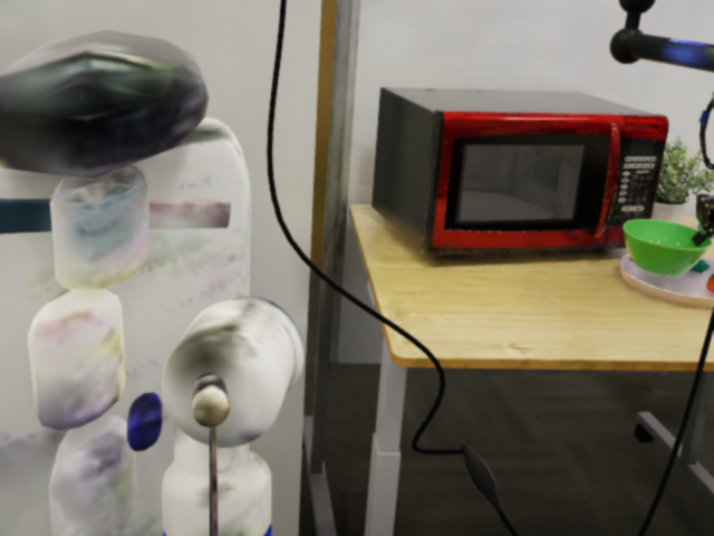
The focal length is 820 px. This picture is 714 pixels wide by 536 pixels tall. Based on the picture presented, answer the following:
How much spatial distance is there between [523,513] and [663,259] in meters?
1.002

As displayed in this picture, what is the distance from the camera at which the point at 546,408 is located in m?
2.743

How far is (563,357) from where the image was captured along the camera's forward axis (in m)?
1.252

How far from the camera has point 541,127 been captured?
59.99 inches

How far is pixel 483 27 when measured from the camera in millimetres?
1859

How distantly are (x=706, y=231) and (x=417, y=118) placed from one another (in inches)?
22.64

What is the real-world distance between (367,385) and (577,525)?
2.873 ft

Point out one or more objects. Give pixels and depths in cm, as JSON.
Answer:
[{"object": "bright green bowl", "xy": [653, 247], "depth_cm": 147.3}]

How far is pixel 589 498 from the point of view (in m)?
2.293

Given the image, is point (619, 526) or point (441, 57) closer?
point (441, 57)

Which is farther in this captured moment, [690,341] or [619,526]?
[619,526]

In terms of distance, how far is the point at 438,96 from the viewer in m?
1.680

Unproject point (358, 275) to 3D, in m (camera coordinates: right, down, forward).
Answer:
(0.004, 0.018, 2.010)

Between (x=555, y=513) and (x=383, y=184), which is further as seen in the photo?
(x=555, y=513)

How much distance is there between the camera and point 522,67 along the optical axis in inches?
74.82

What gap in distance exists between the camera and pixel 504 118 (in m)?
1.500

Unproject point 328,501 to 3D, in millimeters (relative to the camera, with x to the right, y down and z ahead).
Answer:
(-70, 579, 2041)

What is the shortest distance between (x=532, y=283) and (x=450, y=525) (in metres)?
0.891
